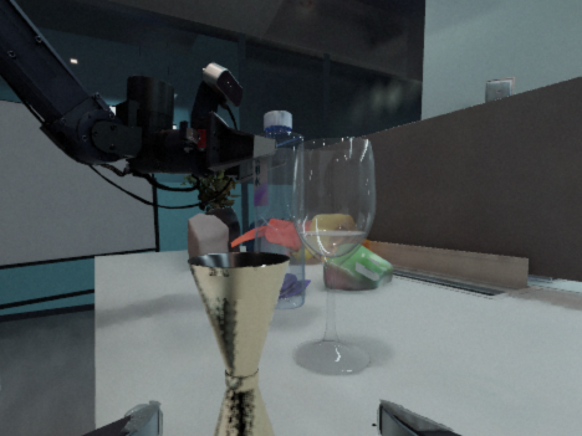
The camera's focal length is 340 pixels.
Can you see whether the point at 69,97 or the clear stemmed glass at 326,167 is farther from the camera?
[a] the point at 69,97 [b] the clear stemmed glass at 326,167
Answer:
[a]
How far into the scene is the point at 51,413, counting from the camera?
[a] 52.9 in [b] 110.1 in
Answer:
[a]
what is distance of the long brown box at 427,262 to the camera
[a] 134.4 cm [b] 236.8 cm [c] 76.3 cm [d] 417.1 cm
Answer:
[c]
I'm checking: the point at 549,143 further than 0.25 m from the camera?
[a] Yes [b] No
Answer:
[a]
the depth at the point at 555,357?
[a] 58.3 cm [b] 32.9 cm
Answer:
[b]
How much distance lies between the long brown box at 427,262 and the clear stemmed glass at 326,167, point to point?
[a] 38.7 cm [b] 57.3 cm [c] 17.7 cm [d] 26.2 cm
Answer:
[b]
